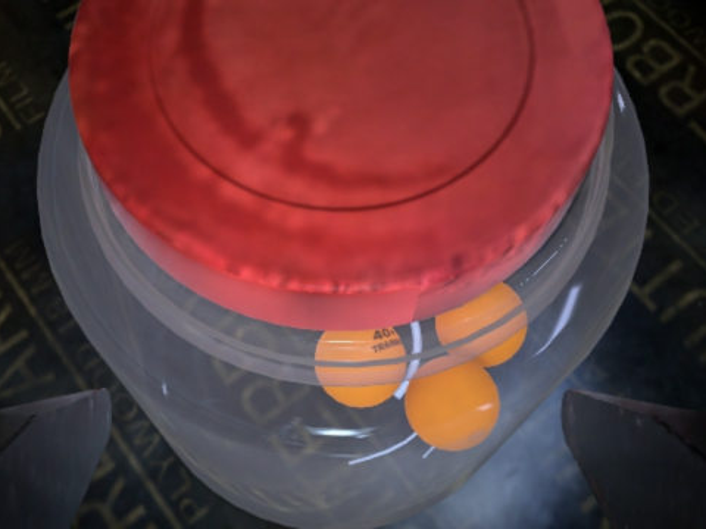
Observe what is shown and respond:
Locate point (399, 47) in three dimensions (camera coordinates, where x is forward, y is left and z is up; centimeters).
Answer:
(20.1, -1.1, 5.1)

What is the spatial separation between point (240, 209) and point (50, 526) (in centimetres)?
9.1

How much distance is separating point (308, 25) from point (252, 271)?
6.5cm

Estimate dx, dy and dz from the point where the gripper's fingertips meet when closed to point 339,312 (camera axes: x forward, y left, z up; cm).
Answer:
(4.7, 0.0, 1.2)

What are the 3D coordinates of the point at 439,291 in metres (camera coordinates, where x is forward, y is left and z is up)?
(0.184, -0.018, -0.006)

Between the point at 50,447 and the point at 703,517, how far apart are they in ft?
0.239

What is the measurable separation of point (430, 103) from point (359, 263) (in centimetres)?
4.4

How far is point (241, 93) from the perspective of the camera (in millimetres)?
194

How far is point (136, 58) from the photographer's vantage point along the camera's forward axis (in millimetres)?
196

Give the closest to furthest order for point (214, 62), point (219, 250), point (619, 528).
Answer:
point (619, 528) → point (219, 250) → point (214, 62)

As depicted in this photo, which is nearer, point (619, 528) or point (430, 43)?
point (619, 528)

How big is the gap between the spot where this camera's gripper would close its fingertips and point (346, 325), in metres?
0.055

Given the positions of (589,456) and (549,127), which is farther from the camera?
(549,127)

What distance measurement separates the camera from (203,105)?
193 mm

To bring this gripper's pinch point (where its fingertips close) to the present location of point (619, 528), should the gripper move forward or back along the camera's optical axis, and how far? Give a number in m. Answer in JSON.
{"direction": "back", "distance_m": 0.027}

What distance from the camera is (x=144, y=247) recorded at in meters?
0.197

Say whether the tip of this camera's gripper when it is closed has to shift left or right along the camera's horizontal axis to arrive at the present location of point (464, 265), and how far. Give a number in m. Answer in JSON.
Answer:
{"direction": "right", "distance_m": 0.026}

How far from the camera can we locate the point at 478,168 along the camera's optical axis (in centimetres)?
18.7

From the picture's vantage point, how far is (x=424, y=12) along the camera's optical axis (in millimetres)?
205

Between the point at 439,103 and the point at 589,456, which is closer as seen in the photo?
the point at 589,456

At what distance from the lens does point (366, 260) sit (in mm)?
177

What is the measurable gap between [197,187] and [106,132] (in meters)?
0.025

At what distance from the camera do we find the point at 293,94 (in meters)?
0.195

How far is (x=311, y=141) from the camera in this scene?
0.623ft

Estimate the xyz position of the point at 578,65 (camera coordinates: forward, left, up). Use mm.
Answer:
(199, -52, 46)

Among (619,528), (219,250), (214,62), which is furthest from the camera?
(214,62)
